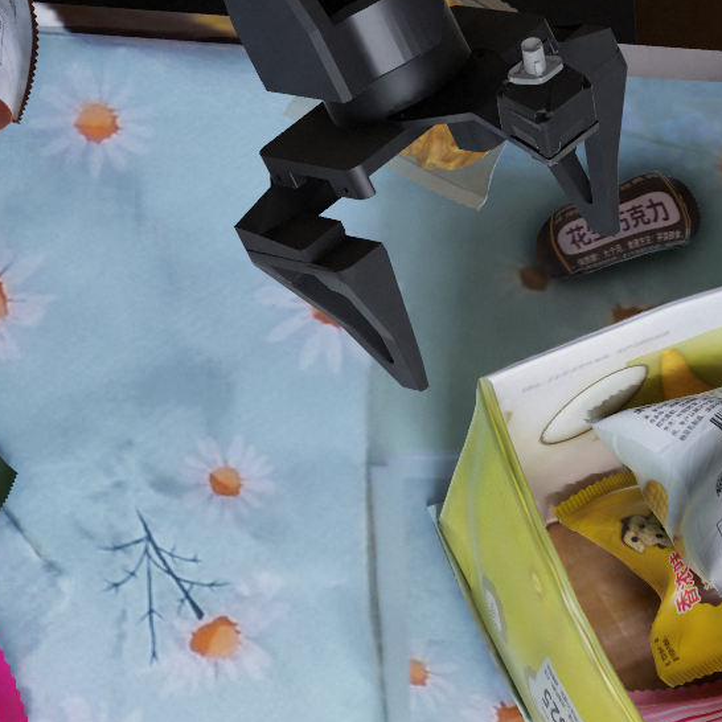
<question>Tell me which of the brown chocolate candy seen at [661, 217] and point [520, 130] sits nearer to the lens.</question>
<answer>Point [520, 130]</answer>
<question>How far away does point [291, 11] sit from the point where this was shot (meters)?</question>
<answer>1.59 m</answer>
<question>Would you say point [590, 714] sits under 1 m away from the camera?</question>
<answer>No</answer>
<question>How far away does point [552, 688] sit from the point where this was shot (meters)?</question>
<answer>1.79 m</answer>
